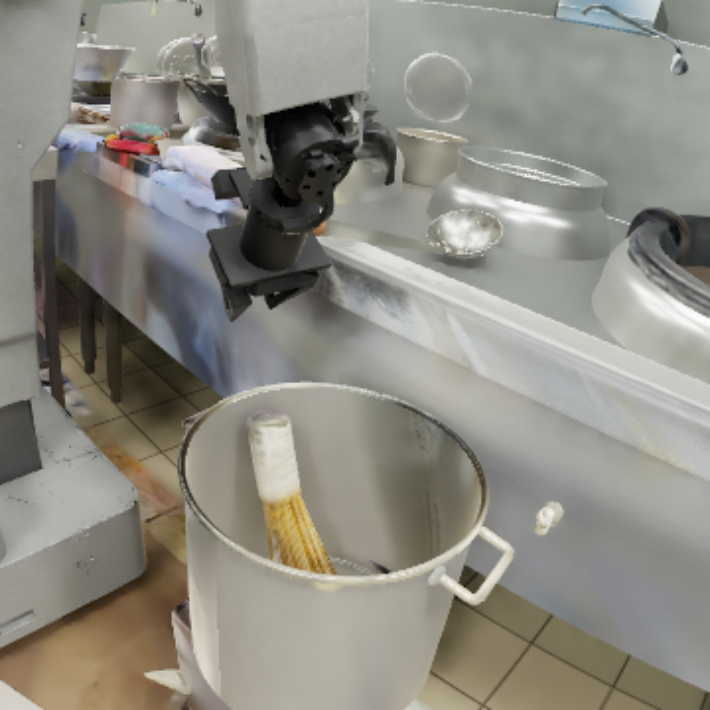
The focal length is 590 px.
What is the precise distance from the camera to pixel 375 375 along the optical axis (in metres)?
0.721

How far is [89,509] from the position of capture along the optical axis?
37.54 inches

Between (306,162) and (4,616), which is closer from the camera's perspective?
(306,162)

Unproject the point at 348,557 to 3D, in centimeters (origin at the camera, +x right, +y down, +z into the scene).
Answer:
(-1.5, 29.7, 83.0)

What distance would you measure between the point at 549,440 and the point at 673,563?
0.190 metres

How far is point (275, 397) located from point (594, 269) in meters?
0.661

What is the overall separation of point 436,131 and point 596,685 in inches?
57.26

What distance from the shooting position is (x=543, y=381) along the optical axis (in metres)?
0.552

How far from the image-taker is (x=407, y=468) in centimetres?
71.1

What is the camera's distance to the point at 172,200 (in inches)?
35.91

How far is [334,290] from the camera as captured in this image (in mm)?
710

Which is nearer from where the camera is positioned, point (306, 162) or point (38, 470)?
point (306, 162)

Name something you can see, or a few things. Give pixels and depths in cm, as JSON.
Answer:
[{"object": "bamboo wok brush", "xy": [294, 521], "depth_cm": 66.5}, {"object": "steel stock pot", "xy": [322, 641], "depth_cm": 47.9}, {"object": "steel water pot", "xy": [555, 213], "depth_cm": 101.7}, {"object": "steel ladle", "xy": [460, 241], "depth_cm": 98.0}]

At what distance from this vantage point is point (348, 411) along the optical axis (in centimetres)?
71.1

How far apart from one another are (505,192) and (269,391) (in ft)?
2.052

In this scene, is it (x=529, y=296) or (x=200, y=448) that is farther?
(x=529, y=296)

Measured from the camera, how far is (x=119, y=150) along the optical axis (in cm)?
100.1

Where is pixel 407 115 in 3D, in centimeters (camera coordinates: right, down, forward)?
(14.4, -69.7, 160.7)
